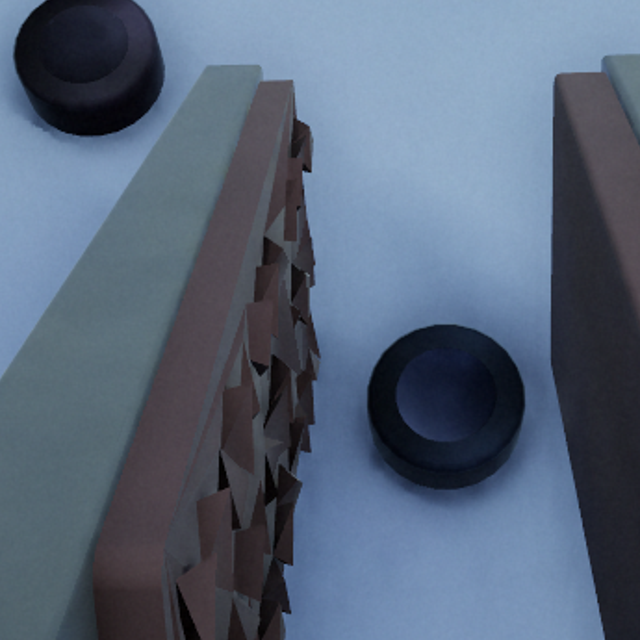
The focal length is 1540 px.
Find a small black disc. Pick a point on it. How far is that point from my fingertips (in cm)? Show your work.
Where the fingertips would meet: pixel (434, 224), depth ≈ 9.6 cm
Small black disc: pixel (429, 394), depth ≈ 10.5 cm
Ahead = object depth − fingertip depth = 10.5 − 9.6 = 0.9 cm
Right of the fingertips ≈ 0.0 cm
Down from the fingertips ≈ 1.1 cm
Straight-line distance = √(ahead² + right² + down²) = √(0.9² + 0.0² + 1.1²) = 1.4 cm
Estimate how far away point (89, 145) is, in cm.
11.8
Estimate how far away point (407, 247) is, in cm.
11.4
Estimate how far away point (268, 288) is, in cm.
6.9
